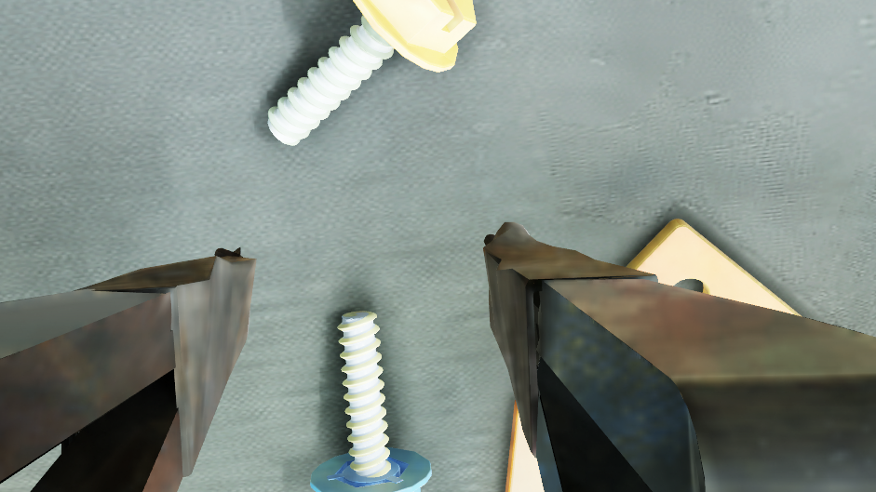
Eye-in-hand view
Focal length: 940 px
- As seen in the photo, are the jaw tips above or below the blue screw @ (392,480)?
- above
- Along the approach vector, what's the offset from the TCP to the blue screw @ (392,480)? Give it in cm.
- 7.6 centimetres
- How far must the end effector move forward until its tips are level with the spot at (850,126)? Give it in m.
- 0.117 metres
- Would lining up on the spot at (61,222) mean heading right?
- no
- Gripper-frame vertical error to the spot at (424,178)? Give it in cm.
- down: 3.5 centimetres
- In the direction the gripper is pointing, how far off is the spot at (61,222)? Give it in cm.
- 9.8 centimetres
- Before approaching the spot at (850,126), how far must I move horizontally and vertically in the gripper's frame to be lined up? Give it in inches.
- right: 4.7 inches, then down: 0.9 inches
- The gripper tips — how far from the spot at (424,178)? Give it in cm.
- 11.2 centimetres
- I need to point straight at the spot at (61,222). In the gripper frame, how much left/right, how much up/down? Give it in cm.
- left: 9.1 centimetres, then down: 4.4 centimetres
